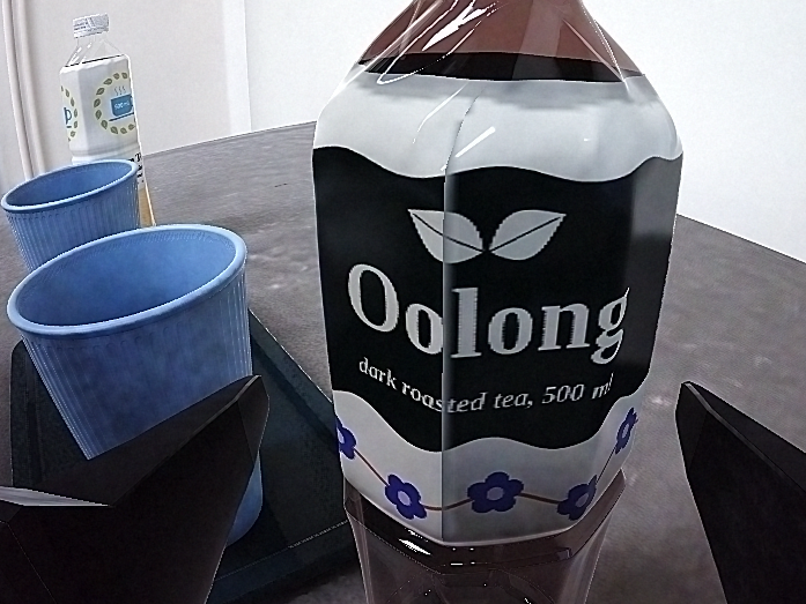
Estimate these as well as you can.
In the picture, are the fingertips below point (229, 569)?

No.

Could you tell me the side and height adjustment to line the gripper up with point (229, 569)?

87 mm to the left and 98 mm down in the gripper's own frame.

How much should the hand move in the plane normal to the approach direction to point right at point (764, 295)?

The alignment correction needed for point (764, 295) in gripper coordinates is 224 mm to the right and 96 mm down.

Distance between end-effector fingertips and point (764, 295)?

The gap is 362 mm.

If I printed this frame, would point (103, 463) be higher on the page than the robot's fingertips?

No.

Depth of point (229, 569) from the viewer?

Approximately 195 mm.

